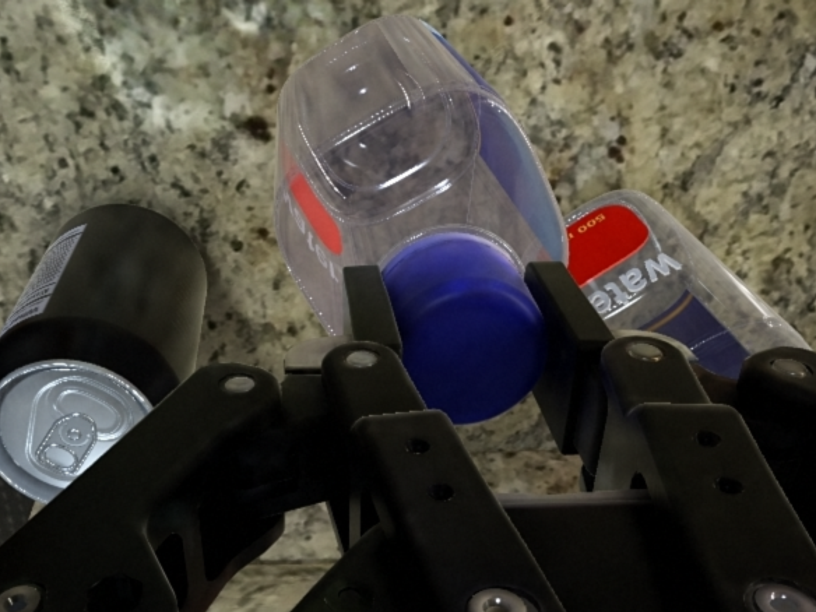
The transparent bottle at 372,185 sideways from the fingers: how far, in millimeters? Roughly 14mm left.
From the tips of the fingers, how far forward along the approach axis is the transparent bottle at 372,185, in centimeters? The transparent bottle at 372,185 is 2cm ahead.
